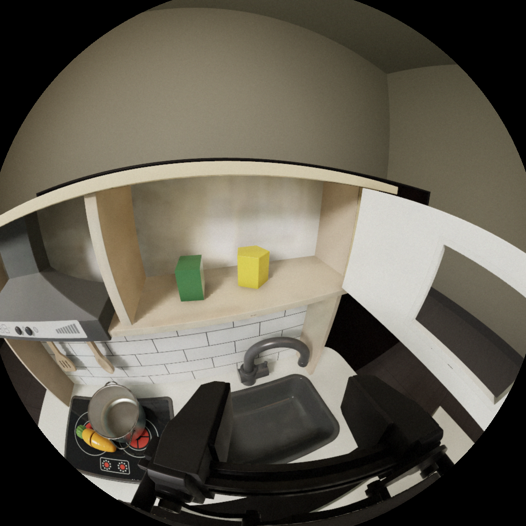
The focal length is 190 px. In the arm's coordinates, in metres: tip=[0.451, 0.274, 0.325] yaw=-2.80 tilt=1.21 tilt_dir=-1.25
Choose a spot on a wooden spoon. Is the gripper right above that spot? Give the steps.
Wooden spoon: at (106, 367)
Where the gripper would land: (263, 461)
Error right in the picture ≈ -0.295 m
Error up in the picture ≈ 0.090 m
Picture right, in the arm's axes = (cos(yaw), sin(yaw)) = (cos(-2.80), sin(-2.80)) = (-0.942, -0.335)
Picture up, in the arm's axes = (-sin(yaw), cos(yaw)) = (0.335, -0.942)
Move = error right · picture right + error up · picture up = -0.295 · (-0.942, -0.335) + 0.090 · (0.335, -0.942) = (0.308, 0.014) m
Goal = tip + move = (0.451, 0.274) + (0.308, 0.014) = (0.759, 0.288) m
Distance to move = √(0.308² + 0.014²) = 0.308 m
Lined up (within 0.02 m)? 0.308 ≥ 0.02, so no
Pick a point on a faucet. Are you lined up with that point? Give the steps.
Faucet: at (296, 342)
Where the gripper would land: (263, 461)
Error right in the picture ≈ 0.051 m
Error up in the picture ≈ 0.178 m
Picture right, in the arm's axes = (cos(yaw), sin(yaw)) = (cos(-2.80), sin(-2.80)) = (-0.942, -0.335)
Picture up, in the arm's axes = (-sin(yaw), cos(yaw)) = (0.335, -0.942)
Move = error right · picture right + error up · picture up = 0.051 · (-0.942, -0.335) + 0.178 · (0.335, -0.942) = (0.012, -0.185) m
Goal = tip + move = (0.451, 0.274) + (0.012, -0.185) = (0.463, 0.089) m
Distance to move = √(0.012² + (-0.185)²) = 0.185 m
Lined up (within 0.02 m)? 0.185 ≥ 0.02, so no
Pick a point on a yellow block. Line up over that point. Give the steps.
Yellow block: at (248, 265)
Where the gripper would land: (263, 461)
Error right in the picture ≈ -0.027 m
Error up in the picture ≈ 0.151 m
Picture right, in the arm's axes = (cos(yaw), sin(yaw)) = (cos(-2.80), sin(-2.80)) = (-0.942, -0.335)
Picture up, in the arm's axes = (-sin(yaw), cos(yaw)) = (0.335, -0.942)
Move = error right · picture right + error up · picture up = -0.027 · (-0.942, -0.335) + 0.151 · (0.335, -0.942) = (0.076, -0.133) m
Goal = tip + move = (0.451, 0.274) + (0.076, -0.133) = (0.527, 0.141) m
Distance to move = √(0.076² + (-0.133)²) = 0.153 m
Already lined up (within 0.02 m)? 0.153 ≥ 0.02, so no
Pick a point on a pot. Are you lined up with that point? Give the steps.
Pot: at (108, 405)
Where the gripper would land: (263, 461)
Error right in the picture ≈ -0.327 m
Error up in the picture ≈ 0.039 m
Picture right, in the arm's axes = (cos(yaw), sin(yaw)) = (cos(-2.80), sin(-2.80)) = (-0.942, -0.335)
Picture up, in the arm's axes = (-sin(yaw), cos(yaw)) = (0.335, -0.942)
Move = error right · picture right + error up · picture up = -0.327 · (-0.942, -0.335) + 0.039 · (0.335, -0.942) = (0.321, 0.073) m
Goal = tip + move = (0.451, 0.274) + (0.321, 0.073) = (0.772, 0.347) m
Distance to move = √(0.321² + 0.073²) = 0.329 m
Lined up (within 0.02 m)? 0.329 ≥ 0.02, so no
